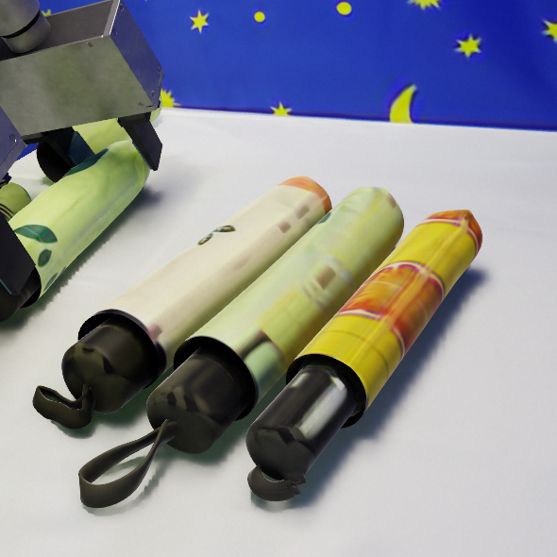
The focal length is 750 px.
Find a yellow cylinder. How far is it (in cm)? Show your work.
Position in the image: (367, 328)
Edge pixels: (361, 285), (421, 332)
Size in pixels = √((421 − 361)² + (332 − 285)²) = 76 px
Actual size ≈ 4.3 cm
Depth = focal length × actual size / size in pixels = 750 × 4.3 / 76 = 42.4 cm
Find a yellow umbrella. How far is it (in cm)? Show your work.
Position in the image: (318, 418)
Edge pixels: (269, 405), (325, 448)
Size in pixels = √((325 − 269)² + (448 − 405)²) = 71 px
Actual size ≈ 3.3 cm
Depth = focal length × actual size / size in pixels = 750 × 3.3 / 71 = 34.9 cm
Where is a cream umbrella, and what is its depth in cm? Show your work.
Position in the image: (112, 379)
Edge pixels: (69, 347), (122, 406)
Size in pixels = √((122 − 69)² + (406 − 347)²) = 79 px
Actual size ≈ 4.2 cm
Depth = focal length × actual size / size in pixels = 750 × 4.2 / 79 = 39.9 cm
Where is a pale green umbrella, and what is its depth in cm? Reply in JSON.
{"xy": [200, 387], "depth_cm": 37.4}
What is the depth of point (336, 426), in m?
0.365
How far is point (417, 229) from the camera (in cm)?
51.3
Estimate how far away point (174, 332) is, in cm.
41.6
